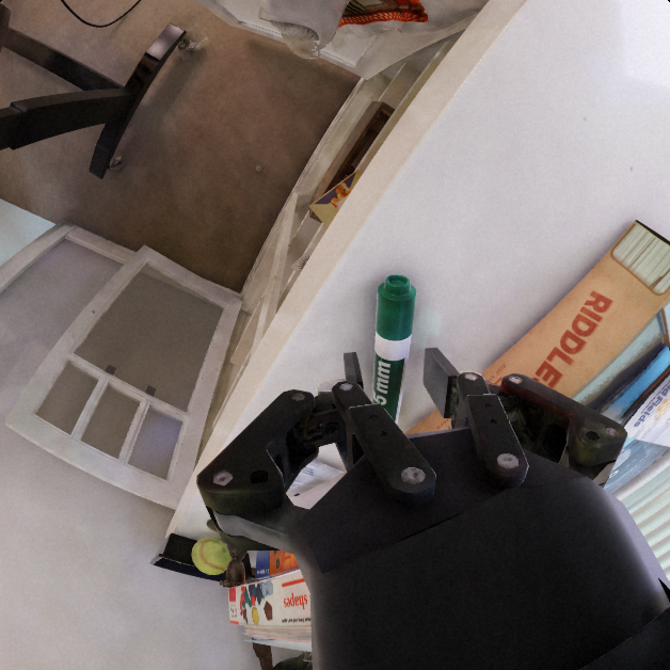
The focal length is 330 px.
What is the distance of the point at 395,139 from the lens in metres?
0.143

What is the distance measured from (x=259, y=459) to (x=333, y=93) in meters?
1.180

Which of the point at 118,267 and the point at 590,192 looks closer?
the point at 590,192

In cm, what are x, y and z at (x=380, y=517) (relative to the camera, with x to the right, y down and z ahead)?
(1.0, 4.1, 6.5)

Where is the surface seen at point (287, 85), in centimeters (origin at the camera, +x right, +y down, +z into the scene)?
(-16.0, -84.0, 86.7)

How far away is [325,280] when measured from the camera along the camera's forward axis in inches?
5.99

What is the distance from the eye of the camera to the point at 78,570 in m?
0.420

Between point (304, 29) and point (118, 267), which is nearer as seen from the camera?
point (304, 29)

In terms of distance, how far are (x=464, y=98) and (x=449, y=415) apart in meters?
0.135

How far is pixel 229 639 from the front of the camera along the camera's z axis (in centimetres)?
48.6

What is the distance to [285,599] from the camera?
0.716 ft

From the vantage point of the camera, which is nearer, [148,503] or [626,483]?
[626,483]

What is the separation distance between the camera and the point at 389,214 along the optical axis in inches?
5.18

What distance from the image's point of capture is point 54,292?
0.853 m

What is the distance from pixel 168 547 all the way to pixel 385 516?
1.745 feet

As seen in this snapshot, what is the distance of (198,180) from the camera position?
3.468 ft

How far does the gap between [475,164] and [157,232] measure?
136.5cm

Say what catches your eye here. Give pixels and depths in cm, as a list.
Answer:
- marker [386,367]: 16.4 cm
- blue picture book [608,409]: 13.6 cm
